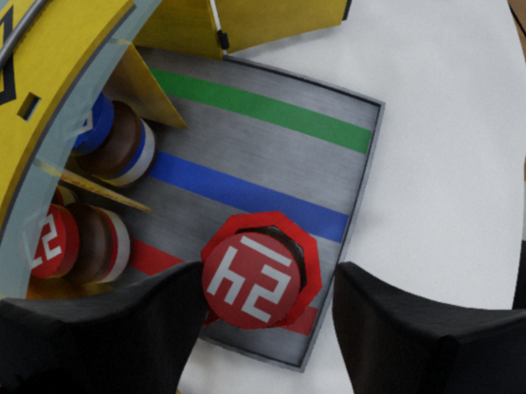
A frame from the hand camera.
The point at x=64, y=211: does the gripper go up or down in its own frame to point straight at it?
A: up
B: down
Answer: A
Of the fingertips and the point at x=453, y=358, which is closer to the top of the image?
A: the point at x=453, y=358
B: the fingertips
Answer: B
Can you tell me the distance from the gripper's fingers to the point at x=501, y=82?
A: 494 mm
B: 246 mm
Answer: B
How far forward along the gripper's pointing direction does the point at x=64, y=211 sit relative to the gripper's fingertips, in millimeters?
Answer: 6 mm
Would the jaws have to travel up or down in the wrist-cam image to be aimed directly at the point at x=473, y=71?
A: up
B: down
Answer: A
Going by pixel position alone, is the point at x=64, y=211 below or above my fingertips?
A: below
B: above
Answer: B
